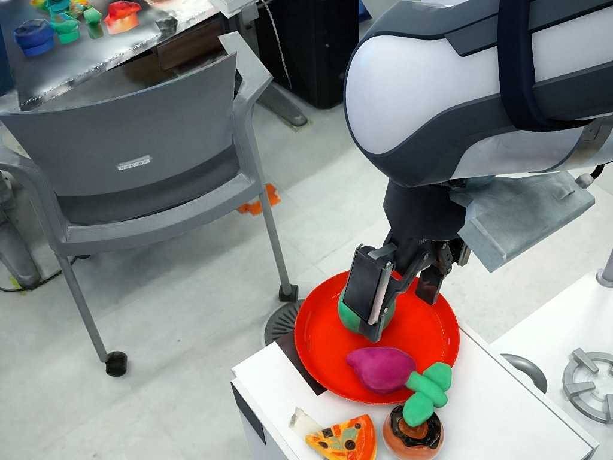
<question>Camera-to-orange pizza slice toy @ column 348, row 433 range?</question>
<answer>0.65m</answer>
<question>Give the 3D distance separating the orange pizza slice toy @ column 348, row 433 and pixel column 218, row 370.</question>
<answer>1.07m</answer>
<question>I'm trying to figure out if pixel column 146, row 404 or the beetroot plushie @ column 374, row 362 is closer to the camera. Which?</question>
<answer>the beetroot plushie @ column 374, row 362</answer>
